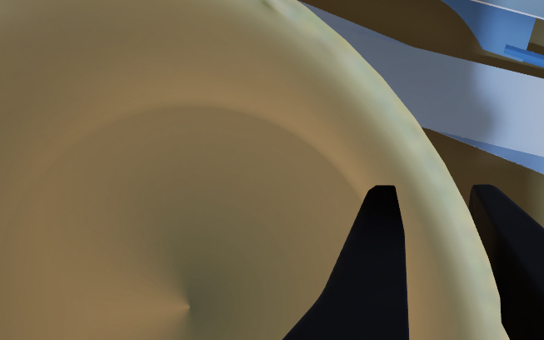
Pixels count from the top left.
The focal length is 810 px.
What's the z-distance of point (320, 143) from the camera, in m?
0.19 m
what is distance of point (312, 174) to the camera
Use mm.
215 mm
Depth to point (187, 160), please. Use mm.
218 mm
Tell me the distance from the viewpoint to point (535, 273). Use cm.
7 cm
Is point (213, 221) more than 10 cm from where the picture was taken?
yes
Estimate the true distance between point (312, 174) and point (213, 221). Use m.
0.03 m
